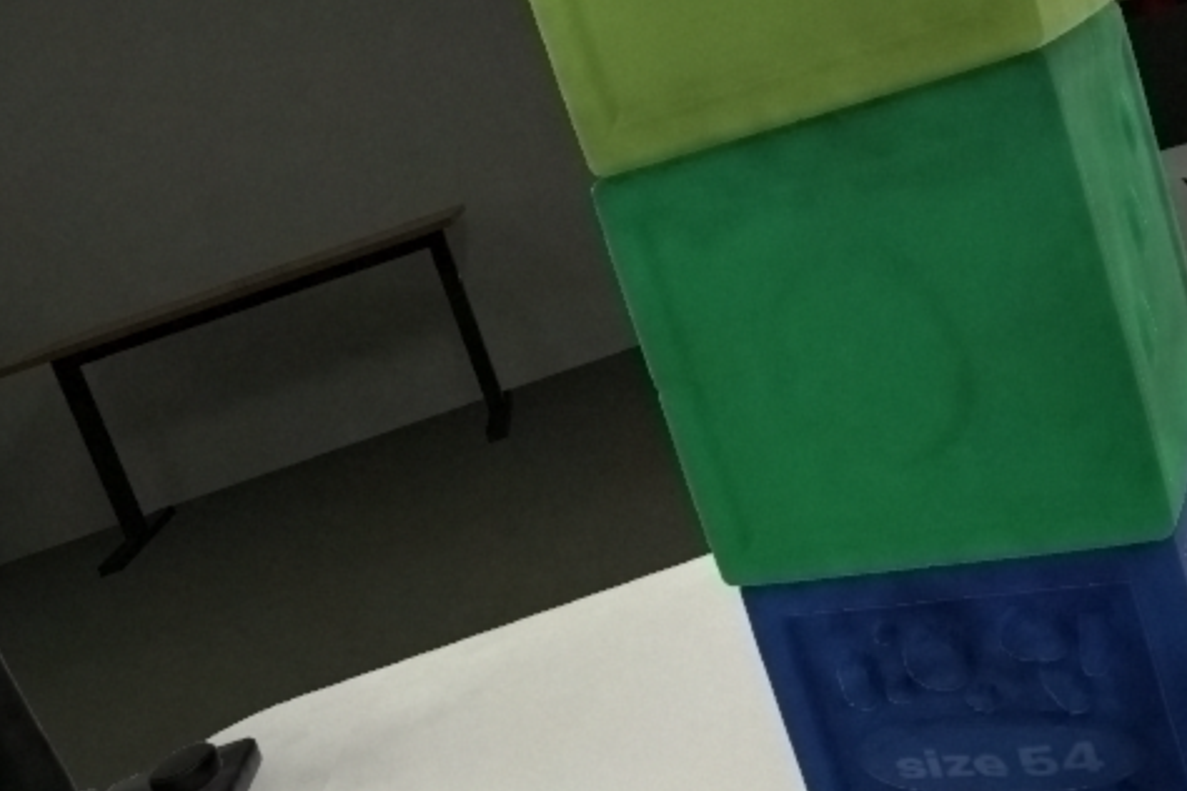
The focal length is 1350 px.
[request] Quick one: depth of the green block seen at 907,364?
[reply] 0.147 m
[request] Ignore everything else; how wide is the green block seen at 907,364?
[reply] 0.071 m
